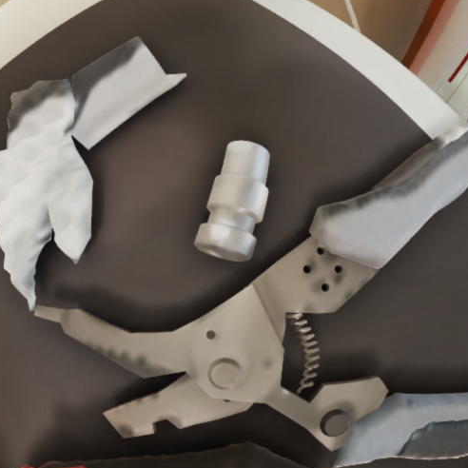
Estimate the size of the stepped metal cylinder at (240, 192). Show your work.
Actual size ≈ 3.5 cm
Endpoints: (220, 257), (257, 143)
Size in pixels = √((257 - 220)² + (257 - 143)²) = 120 px
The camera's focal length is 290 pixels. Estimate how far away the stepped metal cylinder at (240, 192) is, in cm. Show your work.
Distance from the camera = focal length · actual size / size in pixels = 290 · 3.5 / 120 = 8.5 cm
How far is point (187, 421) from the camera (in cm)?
6.6
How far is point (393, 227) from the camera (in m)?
0.072
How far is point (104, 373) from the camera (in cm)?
7.9
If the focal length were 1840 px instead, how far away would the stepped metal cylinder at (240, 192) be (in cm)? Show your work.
Distance from the camera = focal length · actual size / size in pixels = 1840 · 3.5 / 120 = 53.7 cm
